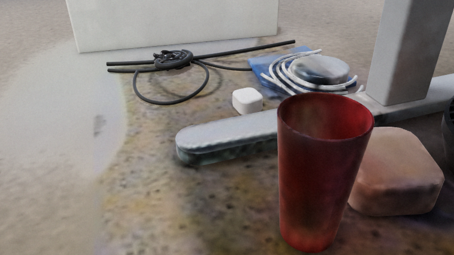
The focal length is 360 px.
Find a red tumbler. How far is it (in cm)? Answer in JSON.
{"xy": [315, 134], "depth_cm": 36.6}
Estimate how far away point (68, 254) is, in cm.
37.4
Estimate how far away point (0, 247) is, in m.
0.39
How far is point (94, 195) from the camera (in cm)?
44.8
